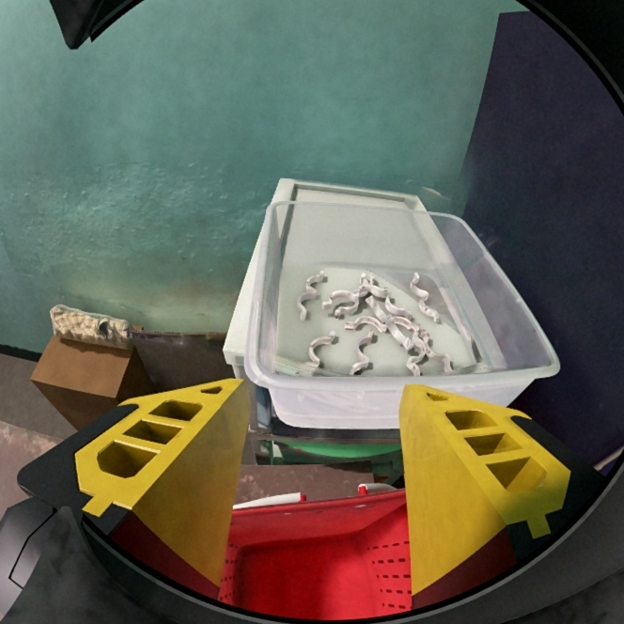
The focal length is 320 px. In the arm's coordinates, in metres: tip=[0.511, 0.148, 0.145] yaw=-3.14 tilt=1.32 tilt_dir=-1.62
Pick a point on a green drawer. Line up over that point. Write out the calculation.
Green drawer: pixel (344, 454)
Going straight down, the gripper lands at: (274, 503)
Error right in the picture ≈ 0.088 m
Error up in the picture ≈ 0.094 m
Picture right, in the arm's axes = (cos(yaw), sin(yaw)) = (cos(-3.14), sin(-3.14)) = (-1.000, -0.002)
Picture up, in the arm's axes = (-sin(yaw), cos(yaw)) = (0.002, -1.000)
Move = error right × picture right + error up × picture up = 0.088 × (-1.000, -0.002) + 0.094 × (0.002, -1.000) = (-0.088, -0.094) m
Goal = tip + move = (0.511, 0.148) + (-0.088, -0.094) = (0.423, 0.054) m
Distance to move = √((-0.088)² + (-0.094)²) = 0.129 m
Already lined up (within 0.02 m)? 0.129 ≥ 0.02, so no
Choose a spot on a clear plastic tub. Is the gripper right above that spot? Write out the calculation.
Clear plastic tub: pixel (465, 286)
Going straight down, the gripper lands at: (274, 503)
Error right in the picture ≈ 0.171 m
Error up in the picture ≈ 0.207 m
Picture right, in the arm's axes = (cos(yaw), sin(yaw)) = (cos(-3.14), sin(-3.14)) = (-1.000, -0.002)
Picture up, in the arm's axes = (-sin(yaw), cos(yaw)) = (0.002, -1.000)
Move = error right × picture right + error up × picture up = 0.171 × (-1.000, -0.002) + 0.207 × (0.002, -1.000) = (-0.171, -0.207) m
Goal = tip + move = (0.511, 0.148) + (-0.171, -0.207) = (0.340, -0.059) m
Distance to move = √((-0.171)² + (-0.207)²) = 0.268 m
Lined up (within 0.02 m)? 0.268 ≥ 0.02, so no
